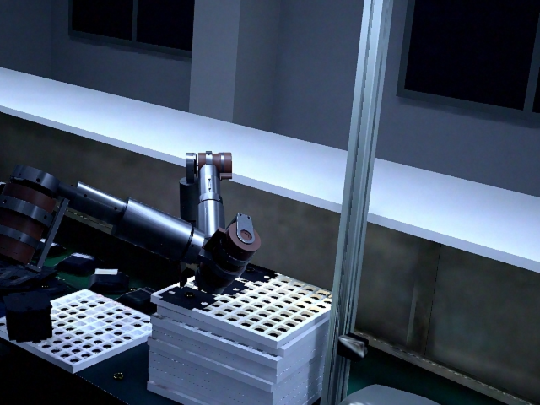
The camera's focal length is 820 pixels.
<question>What depth would a depth sensor at the camera report for the black notched sheet at column 255, row 277? Round it.</question>
<answer>2.0 meters</answer>
<question>How far into the scene is the spot at column 504, row 230, counting from the camera? Round it.</question>
<answer>1.7 meters</answer>
<question>Camera distance of the spot at column 398, row 382? Round it.</question>
<answer>2.0 meters</answer>
<question>depth from camera for the stacked tray at column 184, row 396
Round it.</question>
<answer>1.8 meters</answer>
<question>Give me the depth of the white cavity tray at column 139, row 334. Round it.</question>
<answer>2.2 meters</answer>
<question>Guess how far the spot at column 67, row 196 is from the lens. Round it.</question>
<answer>1.4 meters</answer>
